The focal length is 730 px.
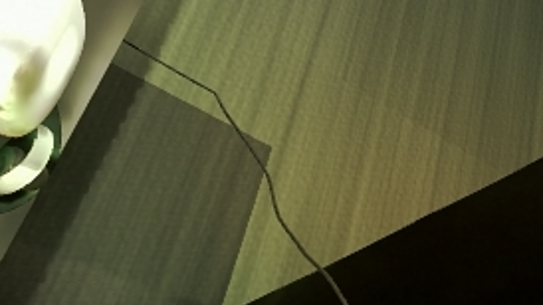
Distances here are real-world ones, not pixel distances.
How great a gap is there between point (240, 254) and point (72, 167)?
18.56 inches

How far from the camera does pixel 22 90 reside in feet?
2.202

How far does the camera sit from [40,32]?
2.242 ft

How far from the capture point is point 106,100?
190.7cm

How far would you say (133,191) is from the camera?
1.845 metres

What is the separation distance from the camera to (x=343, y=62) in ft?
7.699

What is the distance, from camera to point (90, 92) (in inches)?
37.08

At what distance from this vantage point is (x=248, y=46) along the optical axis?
2190 millimetres

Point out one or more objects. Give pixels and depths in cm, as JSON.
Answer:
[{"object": "white curved band", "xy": [14, 171], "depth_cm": 73.3}, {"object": "white vr headset", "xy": [8, 58], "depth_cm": 66.6}]

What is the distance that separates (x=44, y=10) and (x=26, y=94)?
0.265 feet

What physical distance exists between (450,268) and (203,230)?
1211mm

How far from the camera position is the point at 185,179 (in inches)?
75.72

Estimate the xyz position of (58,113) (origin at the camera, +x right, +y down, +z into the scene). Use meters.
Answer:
(-0.254, -0.046, 0.904)

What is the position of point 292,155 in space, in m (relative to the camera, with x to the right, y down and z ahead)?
(0.062, 0.009, 2.111)
